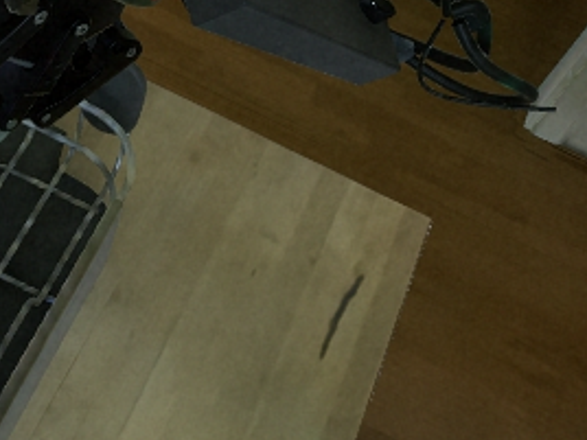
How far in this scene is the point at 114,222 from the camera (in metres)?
0.563

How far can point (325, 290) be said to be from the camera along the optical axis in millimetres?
729

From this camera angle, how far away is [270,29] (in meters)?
0.310

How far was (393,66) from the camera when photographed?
396 millimetres

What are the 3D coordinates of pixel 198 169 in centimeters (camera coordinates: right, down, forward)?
(-7.2, -3.8, 75.4)

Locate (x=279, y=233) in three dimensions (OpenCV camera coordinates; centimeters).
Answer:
(-1.1, 1.0, 74.5)

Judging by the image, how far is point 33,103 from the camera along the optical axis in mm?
429

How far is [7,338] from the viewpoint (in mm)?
535

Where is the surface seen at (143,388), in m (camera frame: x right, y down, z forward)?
(-0.096, 0.108, 0.640)

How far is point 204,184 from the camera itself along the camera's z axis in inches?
29.43

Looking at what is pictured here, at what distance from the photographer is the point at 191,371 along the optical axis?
2.160 ft

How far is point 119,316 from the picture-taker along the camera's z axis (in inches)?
26.10
